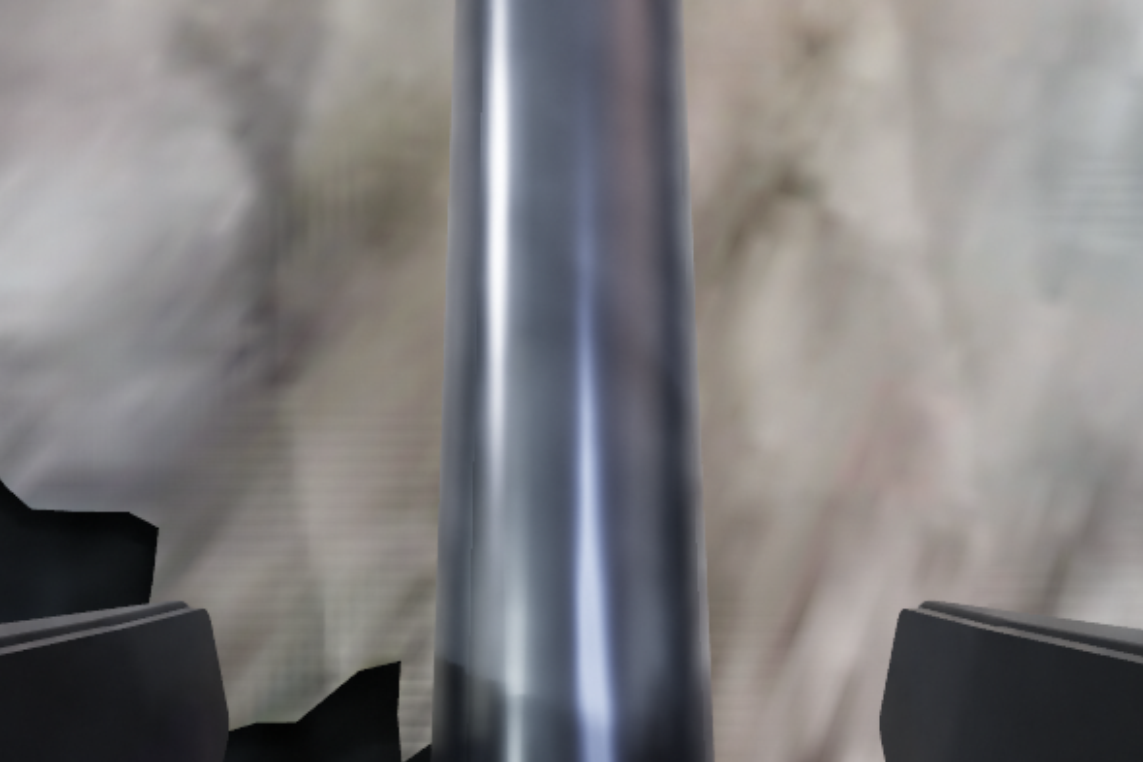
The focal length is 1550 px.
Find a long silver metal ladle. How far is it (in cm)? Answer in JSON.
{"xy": [589, 37], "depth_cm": 12.2}
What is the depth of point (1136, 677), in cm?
6.1
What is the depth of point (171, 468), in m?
0.163
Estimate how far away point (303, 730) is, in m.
0.154
